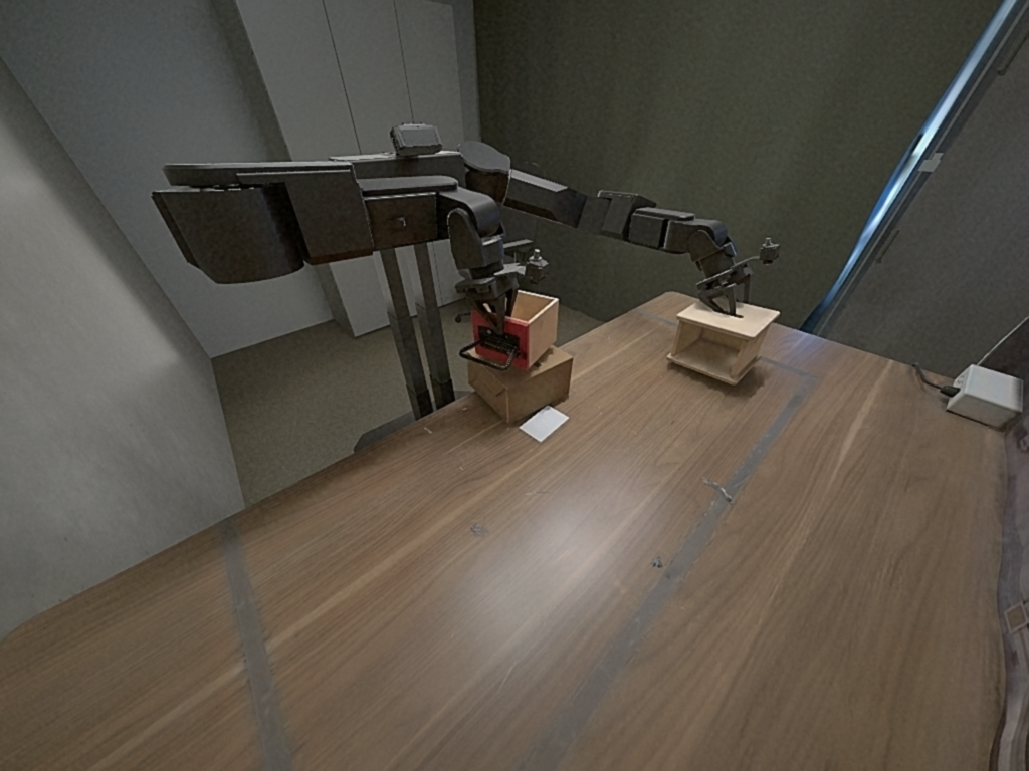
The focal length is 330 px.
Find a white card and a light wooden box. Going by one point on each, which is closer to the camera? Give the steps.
White card: at (537, 425), depth ~ 63.6 cm
Light wooden box: at (704, 338), depth ~ 81.8 cm
Compare the depths: 63.6 < 81.8
Closer: white card
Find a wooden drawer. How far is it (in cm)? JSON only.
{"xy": [522, 333], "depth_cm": 55.4}
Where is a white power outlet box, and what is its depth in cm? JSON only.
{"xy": [1000, 398], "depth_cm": 60.7}
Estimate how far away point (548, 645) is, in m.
0.370
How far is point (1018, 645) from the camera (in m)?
0.349
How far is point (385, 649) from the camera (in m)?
0.370
